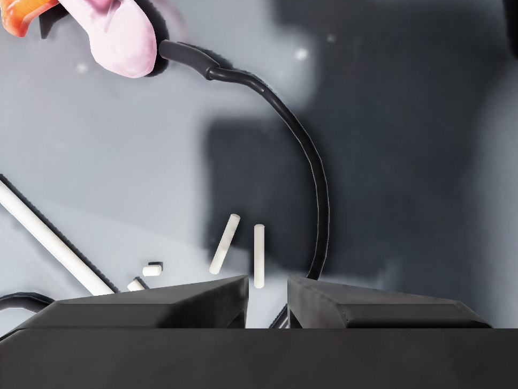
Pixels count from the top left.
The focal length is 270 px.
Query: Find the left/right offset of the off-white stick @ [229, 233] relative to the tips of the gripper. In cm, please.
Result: 1.8 cm left.
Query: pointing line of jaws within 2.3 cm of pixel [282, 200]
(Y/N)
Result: N.
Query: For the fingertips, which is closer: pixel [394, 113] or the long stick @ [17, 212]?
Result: Pixel [394, 113].
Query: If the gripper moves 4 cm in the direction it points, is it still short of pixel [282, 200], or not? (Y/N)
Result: N.
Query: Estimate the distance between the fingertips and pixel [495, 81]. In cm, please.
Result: 13.9 cm.
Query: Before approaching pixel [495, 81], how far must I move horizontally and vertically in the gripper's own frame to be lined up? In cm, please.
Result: 10.6 cm right, then 8.8 cm up.
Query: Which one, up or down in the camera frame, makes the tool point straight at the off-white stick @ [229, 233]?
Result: Up.
